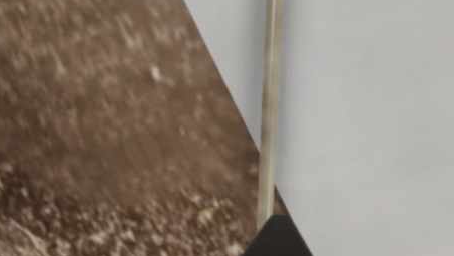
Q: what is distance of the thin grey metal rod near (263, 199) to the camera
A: about 0.140 m
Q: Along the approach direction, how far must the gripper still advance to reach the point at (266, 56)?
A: about 0.035 m
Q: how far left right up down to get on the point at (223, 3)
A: left by 0.017 m, up by 0.044 m
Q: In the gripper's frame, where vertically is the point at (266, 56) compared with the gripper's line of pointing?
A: up by 0.032 m
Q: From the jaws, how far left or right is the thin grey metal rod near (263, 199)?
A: left by 0.006 m
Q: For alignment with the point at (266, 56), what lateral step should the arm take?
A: left by 0.005 m
